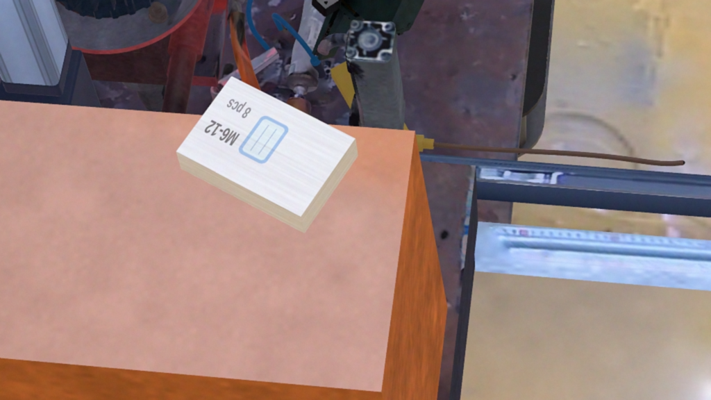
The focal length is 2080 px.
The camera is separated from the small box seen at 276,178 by one hundred seventy-five centimetres.
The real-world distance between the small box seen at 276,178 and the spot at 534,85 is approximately one hundred thirteen centimetres.
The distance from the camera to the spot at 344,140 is one hundred seventy-six centimetres.
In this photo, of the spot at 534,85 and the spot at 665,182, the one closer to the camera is the spot at 665,182.
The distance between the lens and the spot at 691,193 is two hundred twenty-seven centimetres.
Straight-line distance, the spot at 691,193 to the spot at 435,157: twenty-eight centimetres.
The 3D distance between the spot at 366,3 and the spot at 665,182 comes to thirty-eight centimetres.
